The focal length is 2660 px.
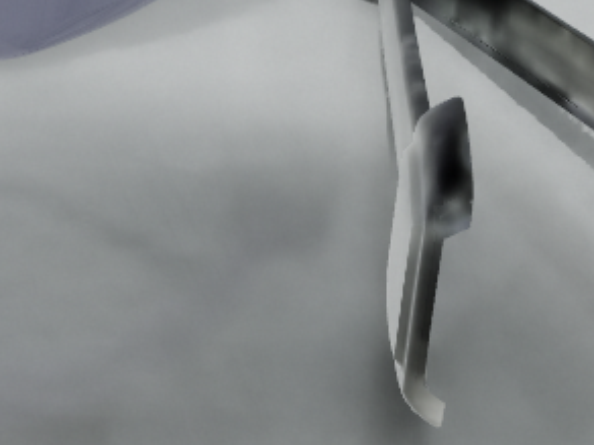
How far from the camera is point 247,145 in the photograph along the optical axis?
0.457 meters

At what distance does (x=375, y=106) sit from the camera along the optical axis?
0.487 meters

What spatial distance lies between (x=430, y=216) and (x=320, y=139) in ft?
0.438

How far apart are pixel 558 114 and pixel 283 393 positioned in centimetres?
15.0

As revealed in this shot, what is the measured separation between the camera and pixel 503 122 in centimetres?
48.7

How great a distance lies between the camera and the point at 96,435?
341 mm

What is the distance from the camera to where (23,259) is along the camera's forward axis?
0.395 metres

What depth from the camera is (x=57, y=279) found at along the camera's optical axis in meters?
0.389

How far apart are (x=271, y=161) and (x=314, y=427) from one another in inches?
4.20

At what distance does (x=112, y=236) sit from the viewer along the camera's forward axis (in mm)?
408

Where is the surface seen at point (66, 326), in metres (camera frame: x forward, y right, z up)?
(0.373, -0.032, -0.015)

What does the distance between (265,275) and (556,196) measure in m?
0.071

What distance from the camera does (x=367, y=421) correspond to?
0.355 meters

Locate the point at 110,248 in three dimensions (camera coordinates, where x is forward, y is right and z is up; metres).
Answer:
(0.404, -0.028, -0.004)

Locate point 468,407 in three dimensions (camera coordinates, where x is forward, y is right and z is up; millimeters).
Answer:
(363, 23, -25)

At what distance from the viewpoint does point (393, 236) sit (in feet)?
1.218

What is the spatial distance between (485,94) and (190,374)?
155mm

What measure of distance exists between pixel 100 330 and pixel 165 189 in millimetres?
62
